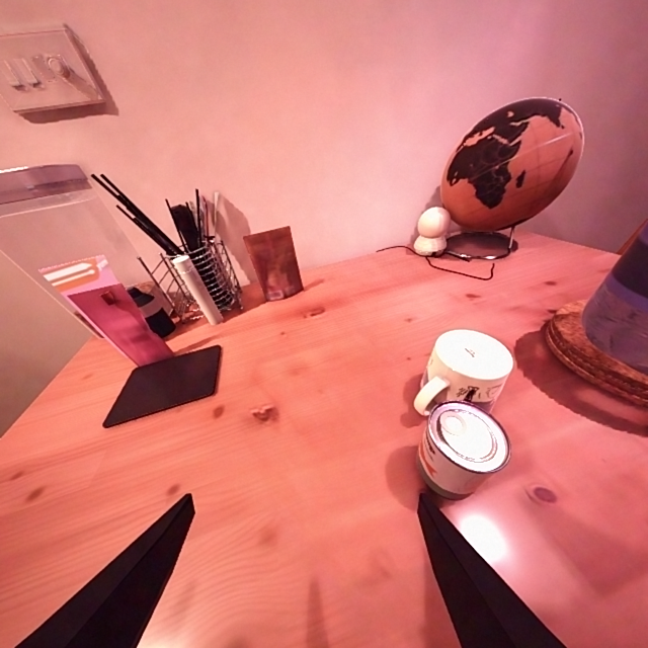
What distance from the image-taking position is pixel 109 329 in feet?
1.14

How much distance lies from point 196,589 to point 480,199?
0.71 metres

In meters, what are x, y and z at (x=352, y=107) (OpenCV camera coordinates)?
(0.062, -0.462, 0.459)

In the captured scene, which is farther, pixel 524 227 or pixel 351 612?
pixel 524 227

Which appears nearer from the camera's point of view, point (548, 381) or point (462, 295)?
point (548, 381)

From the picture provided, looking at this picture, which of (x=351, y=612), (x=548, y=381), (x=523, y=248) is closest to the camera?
(x=351, y=612)

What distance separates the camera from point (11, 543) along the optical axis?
8.78 inches

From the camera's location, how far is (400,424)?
0.26 metres

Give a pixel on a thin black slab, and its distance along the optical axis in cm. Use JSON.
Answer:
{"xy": [167, 380], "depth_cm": 36.2}

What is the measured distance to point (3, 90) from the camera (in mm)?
331

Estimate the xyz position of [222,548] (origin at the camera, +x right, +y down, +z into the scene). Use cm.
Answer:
(-9.4, 20.7, 19.8)

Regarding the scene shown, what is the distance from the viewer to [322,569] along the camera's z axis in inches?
7.07

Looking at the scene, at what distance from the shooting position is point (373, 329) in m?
0.40

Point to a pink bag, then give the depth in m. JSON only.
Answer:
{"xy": [114, 304], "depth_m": 0.333}

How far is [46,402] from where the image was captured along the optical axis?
37.0 centimetres

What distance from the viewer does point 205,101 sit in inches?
15.64

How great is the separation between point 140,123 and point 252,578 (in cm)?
67.6

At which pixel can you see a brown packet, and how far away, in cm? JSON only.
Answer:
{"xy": [279, 286], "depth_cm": 50.1}

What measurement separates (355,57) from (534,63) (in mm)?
445

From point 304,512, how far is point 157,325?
0.45 meters
